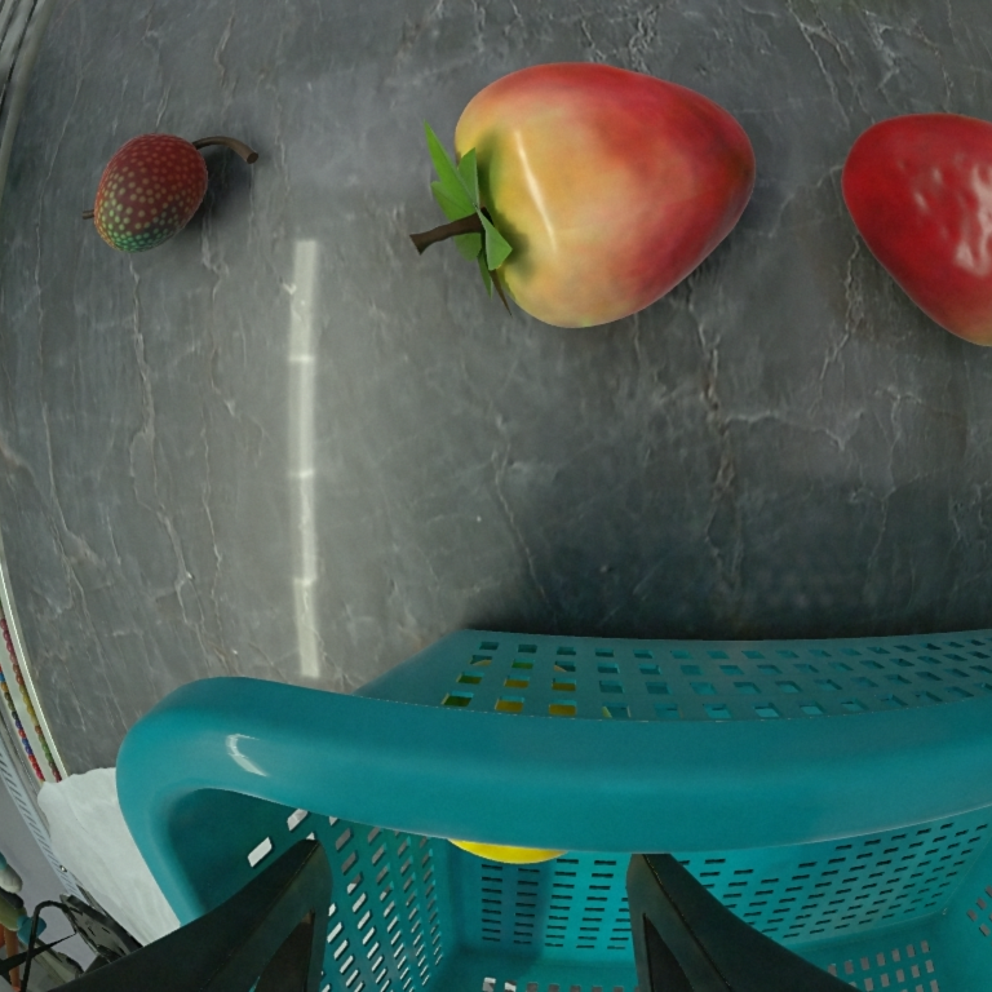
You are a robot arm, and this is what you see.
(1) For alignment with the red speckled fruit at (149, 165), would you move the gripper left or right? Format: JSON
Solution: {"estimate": "left"}
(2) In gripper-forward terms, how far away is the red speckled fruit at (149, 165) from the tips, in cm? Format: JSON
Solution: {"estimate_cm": 6.0}
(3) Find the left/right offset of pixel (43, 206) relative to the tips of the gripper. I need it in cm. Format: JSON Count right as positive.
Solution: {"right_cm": -20.1}
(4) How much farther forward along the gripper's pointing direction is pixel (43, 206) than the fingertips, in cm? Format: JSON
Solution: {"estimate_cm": 11.0}
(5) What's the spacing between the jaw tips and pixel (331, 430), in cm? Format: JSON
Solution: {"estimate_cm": 12.8}
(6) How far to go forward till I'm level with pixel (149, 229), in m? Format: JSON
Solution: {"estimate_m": 0.066}
